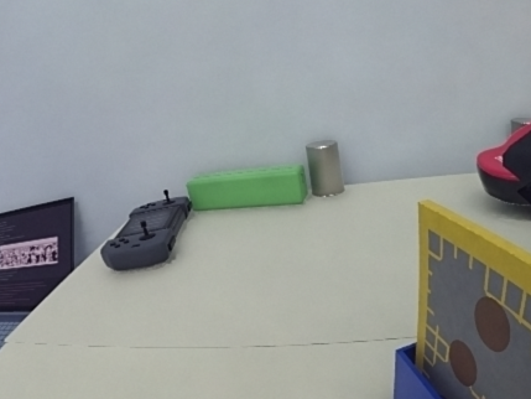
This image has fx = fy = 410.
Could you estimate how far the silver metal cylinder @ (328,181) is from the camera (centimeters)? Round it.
60 centimeters.
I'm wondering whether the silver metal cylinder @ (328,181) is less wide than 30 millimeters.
No.
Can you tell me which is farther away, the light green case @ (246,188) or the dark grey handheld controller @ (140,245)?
The light green case.
